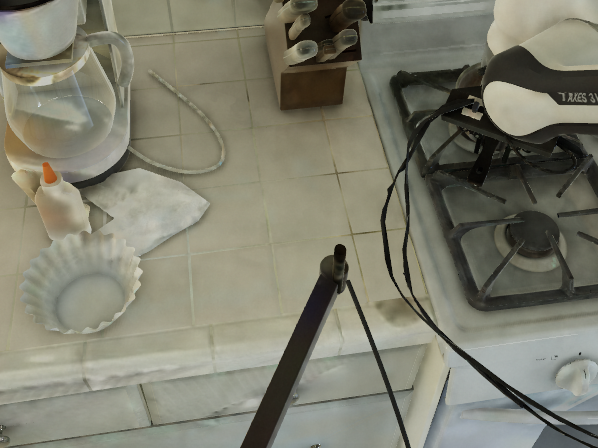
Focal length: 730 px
The depth at the knife at column 308, row 1 is 87.4 cm.
